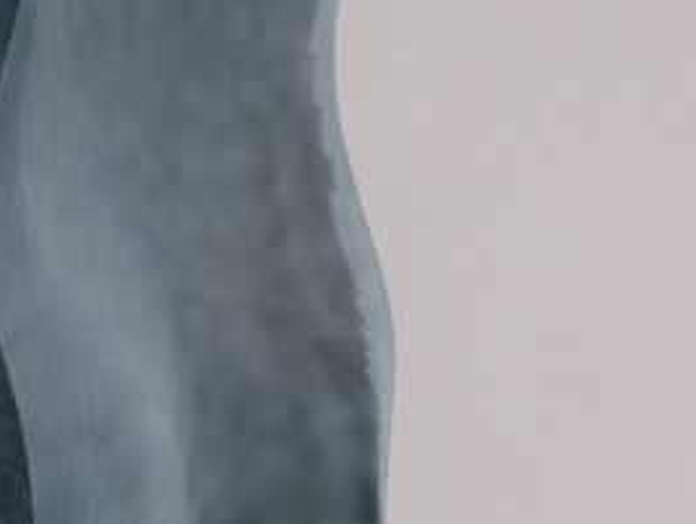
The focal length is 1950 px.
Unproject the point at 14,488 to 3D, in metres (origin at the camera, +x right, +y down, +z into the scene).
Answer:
(-0.031, 0.021, 0.182)

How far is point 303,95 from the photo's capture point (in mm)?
85

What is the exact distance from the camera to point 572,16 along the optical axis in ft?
0.752

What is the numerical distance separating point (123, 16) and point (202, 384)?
20 mm

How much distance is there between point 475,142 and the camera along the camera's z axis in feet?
0.731

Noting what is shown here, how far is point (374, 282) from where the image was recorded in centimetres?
8.4

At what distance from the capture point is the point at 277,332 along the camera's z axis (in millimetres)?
88

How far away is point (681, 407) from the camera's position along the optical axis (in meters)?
0.273

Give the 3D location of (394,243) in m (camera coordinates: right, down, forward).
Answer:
(0.005, -0.002, 0.218)

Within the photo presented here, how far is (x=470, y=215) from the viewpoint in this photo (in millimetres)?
226

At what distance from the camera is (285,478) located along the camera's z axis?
0.287ft

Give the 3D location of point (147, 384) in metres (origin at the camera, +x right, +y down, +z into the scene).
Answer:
(-0.011, 0.006, 0.103)

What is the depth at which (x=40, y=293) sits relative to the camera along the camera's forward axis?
0.404 feet
